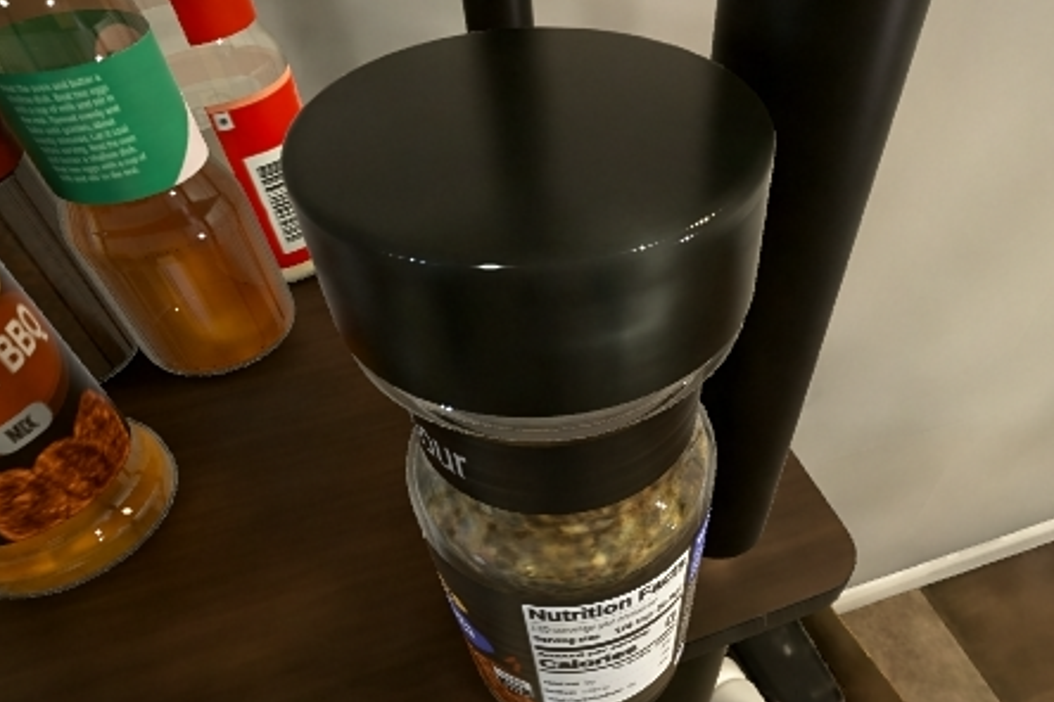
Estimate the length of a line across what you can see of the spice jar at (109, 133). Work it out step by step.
True size ≈ 4.2 cm
Edges: (40, 173), (182, 92)
Apparent size = sqrt((182 - 40)^2 + (173 - 92)^2) = 163 px
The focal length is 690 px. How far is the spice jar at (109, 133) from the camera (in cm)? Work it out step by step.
Distance = focal length * true size / apparent size = 690 * 4.2 / 163 = 17.8 cm
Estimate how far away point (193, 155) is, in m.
0.193
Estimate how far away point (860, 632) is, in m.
1.338
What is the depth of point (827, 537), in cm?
19.1
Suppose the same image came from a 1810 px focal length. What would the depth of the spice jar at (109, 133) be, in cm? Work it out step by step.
Distance = focal length * true size / apparent size = 1810 * 4.2 / 163 = 46.6 cm
